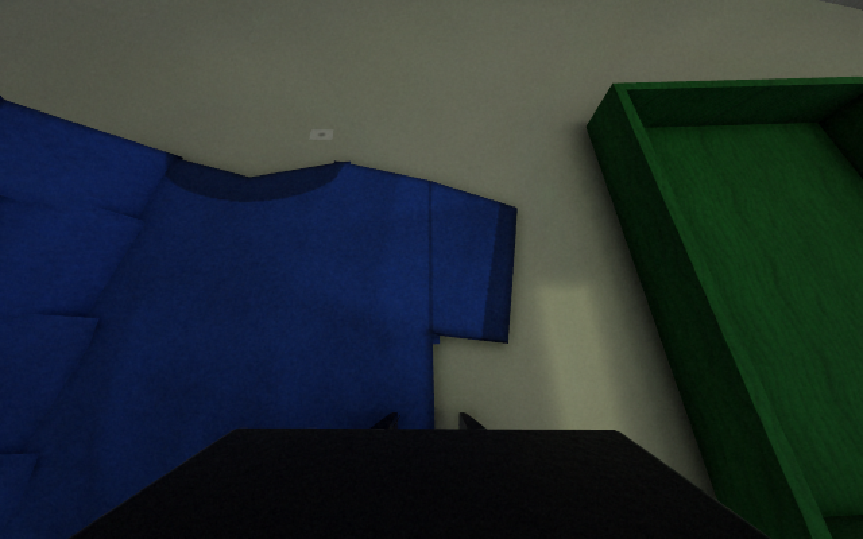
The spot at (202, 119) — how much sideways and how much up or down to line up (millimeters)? 206 mm left; 201 mm up
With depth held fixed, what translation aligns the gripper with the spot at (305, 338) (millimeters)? 78 mm left; 31 mm up
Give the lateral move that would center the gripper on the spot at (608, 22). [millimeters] 199 mm right
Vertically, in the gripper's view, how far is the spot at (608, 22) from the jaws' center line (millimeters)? 335 mm up
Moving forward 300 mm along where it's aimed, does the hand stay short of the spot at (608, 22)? no
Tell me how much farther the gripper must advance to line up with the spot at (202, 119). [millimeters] 128 mm
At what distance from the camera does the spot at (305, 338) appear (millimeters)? 169 mm
